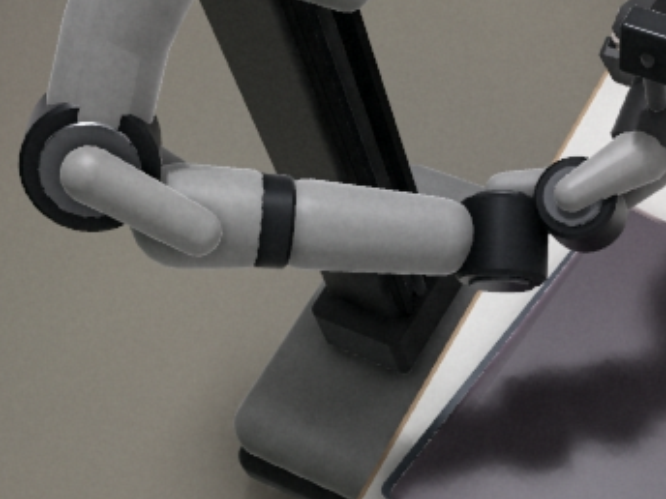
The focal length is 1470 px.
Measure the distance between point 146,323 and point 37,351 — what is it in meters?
0.172

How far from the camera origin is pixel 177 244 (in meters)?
0.945

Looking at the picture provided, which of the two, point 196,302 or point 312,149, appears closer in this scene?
point 312,149

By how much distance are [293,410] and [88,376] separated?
0.478 metres

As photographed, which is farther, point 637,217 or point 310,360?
point 310,360

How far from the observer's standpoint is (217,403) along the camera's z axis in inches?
83.98

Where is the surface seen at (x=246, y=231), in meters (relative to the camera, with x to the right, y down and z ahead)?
(-0.056, -0.012, 0.961)

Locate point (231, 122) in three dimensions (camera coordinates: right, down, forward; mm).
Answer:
(-166, -208, 2433)

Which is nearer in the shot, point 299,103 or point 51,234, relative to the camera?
point 299,103

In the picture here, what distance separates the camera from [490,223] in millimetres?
991

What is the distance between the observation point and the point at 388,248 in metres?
0.981

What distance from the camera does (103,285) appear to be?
2.305 metres

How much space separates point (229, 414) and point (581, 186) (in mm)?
1228

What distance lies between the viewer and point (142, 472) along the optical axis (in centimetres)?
209.8

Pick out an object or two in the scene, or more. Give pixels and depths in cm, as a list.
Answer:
- dark grey closed laptop [606, 374]: 113.7 cm

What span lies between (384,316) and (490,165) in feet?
1.765

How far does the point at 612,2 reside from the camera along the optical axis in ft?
7.831

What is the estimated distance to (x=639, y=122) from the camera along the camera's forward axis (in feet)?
3.193
